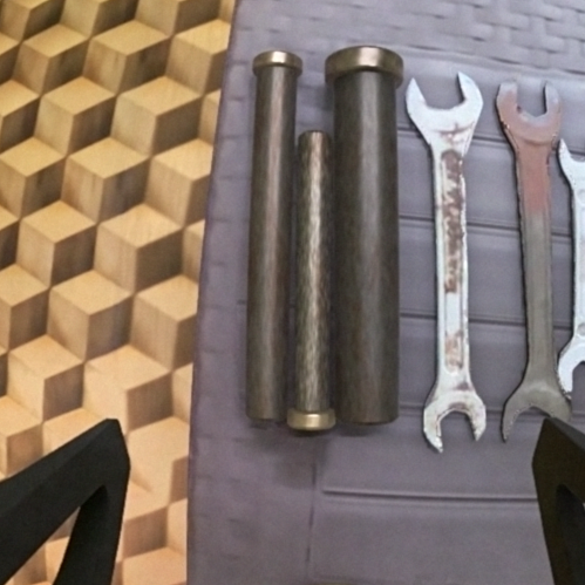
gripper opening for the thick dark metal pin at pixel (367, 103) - 0.029m.
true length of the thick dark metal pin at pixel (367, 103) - 0.171m.
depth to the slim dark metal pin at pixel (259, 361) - 0.260m.
